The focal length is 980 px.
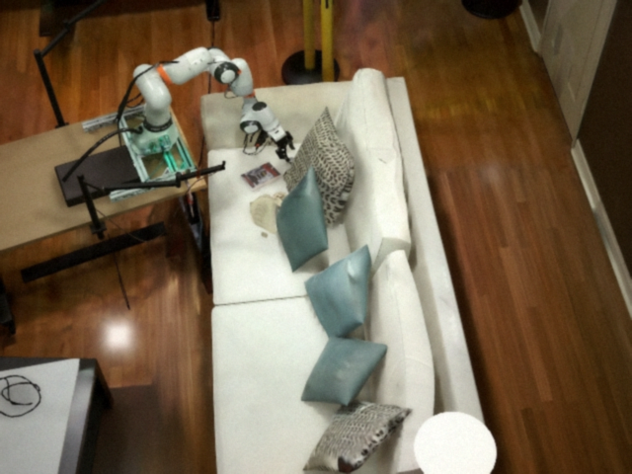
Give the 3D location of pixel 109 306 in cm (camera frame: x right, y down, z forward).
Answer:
(-106.2, 35.7, 503.2)

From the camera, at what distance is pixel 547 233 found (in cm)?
525.0

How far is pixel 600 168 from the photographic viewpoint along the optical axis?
17.074ft

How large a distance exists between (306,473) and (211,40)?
3.132 m

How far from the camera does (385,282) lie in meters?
4.136

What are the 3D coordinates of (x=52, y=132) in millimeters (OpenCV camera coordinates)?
(-1273, -504, 4745)

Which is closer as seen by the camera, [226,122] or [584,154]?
[226,122]

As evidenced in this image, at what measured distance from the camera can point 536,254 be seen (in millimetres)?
5173

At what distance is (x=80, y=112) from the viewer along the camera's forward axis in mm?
5821

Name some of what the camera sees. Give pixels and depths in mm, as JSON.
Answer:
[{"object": "leaf patterned pillow", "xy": [350, 436], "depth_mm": 3809}, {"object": "blue pillow", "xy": [357, 356], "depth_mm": 4036}, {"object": "book", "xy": [250, 178], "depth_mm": 4841}, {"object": "belt post", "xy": [328, 21], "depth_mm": 5021}]

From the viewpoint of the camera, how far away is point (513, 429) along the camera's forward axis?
460.2 cm

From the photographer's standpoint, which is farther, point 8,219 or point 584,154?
point 584,154

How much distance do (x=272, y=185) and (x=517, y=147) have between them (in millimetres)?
1578

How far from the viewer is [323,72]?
17.508ft

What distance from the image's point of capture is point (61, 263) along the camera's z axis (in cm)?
505.1

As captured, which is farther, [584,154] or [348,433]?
[584,154]

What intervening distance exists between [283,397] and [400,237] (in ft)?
2.766

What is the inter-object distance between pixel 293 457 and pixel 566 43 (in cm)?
289.8
